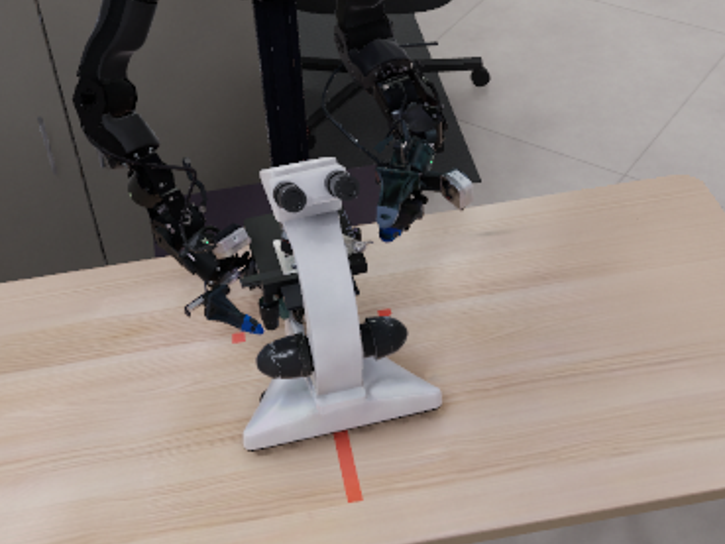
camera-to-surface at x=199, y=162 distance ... 2.4 meters
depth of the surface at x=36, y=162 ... 2.4 meters
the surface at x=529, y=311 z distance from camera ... 1.7 meters
